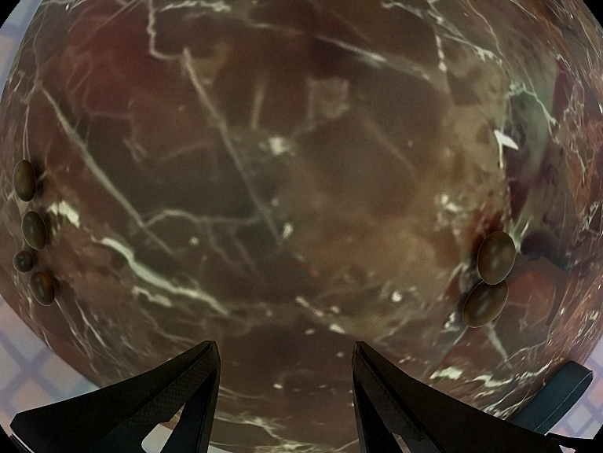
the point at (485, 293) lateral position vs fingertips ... Right by 13.5 centimeters.
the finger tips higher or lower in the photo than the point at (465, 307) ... Lower.
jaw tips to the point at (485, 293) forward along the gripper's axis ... 4.7 centimeters.
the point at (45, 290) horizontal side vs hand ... Left.
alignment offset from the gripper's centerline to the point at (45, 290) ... Left by 23.6 centimeters / down by 1.9 centimeters.
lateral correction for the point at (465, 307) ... Right.
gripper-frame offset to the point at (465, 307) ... Right by 12.5 centimeters / down by 1.8 centimeters / forward by 5.4 centimeters.
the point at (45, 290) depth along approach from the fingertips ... 4.7 centimeters.
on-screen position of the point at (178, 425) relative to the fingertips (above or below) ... Below.
